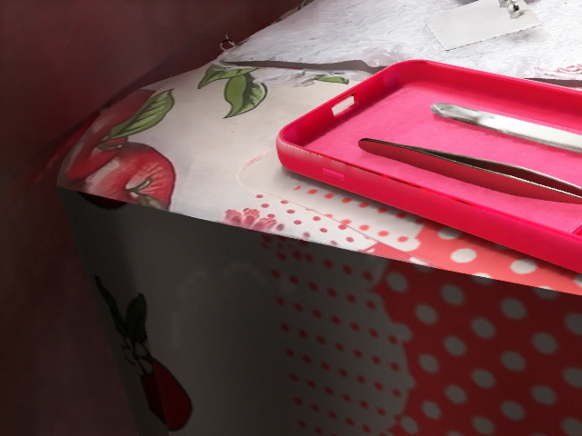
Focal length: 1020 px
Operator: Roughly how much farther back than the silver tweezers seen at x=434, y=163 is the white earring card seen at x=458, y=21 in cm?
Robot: 8.8
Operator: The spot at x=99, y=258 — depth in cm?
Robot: 38.5
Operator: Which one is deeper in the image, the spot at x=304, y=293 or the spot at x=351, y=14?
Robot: spot at x=351, y=14
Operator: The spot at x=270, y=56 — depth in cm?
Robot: 43.3
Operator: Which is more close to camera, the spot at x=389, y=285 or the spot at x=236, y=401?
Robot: spot at x=389, y=285
